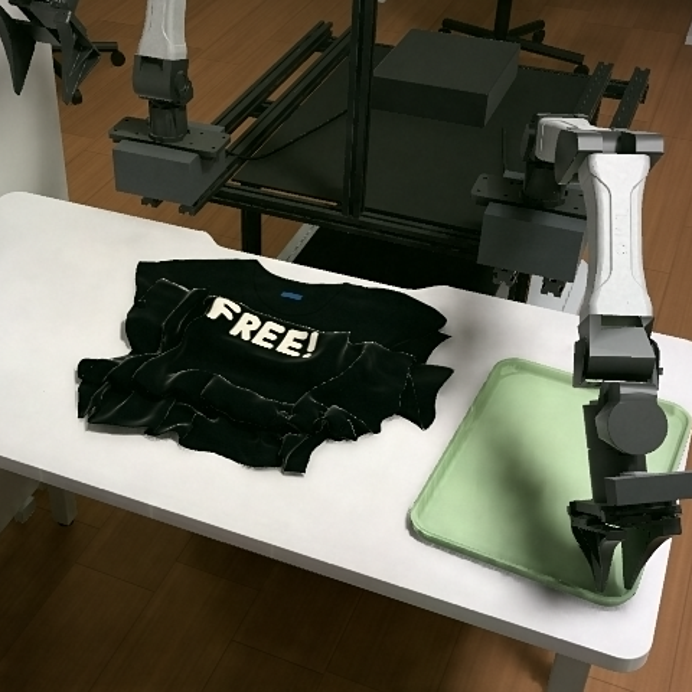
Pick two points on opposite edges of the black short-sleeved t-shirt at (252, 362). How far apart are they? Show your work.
Real size: about 44.8 cm
Edge pixels: (127, 335), (435, 403)
Size in the image = sqrt((435 - 127)^2 + (403 - 335)^2) = 315 px
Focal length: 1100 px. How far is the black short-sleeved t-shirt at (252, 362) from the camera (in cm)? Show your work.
Distance = focal length * real size / size in the image = 1100 * 44.8 / 315 = 156.4 cm
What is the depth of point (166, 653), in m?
2.070
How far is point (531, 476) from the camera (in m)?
1.355
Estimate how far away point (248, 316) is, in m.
1.603
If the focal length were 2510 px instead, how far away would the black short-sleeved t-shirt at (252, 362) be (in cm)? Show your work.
Distance = focal length * real size / size in the image = 2510 * 44.8 / 315 = 357.0 cm
